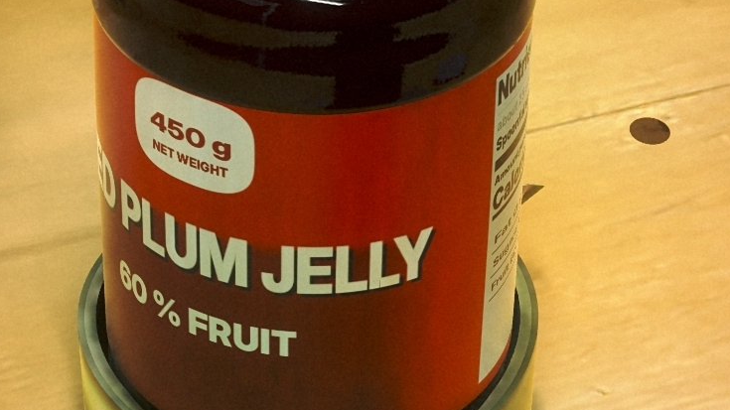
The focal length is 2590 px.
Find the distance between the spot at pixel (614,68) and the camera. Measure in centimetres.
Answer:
56.5 centimetres, roughly.
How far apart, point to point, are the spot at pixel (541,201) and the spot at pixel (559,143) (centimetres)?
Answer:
About 2.0 centimetres.
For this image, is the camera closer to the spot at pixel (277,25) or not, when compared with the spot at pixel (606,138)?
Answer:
Yes.
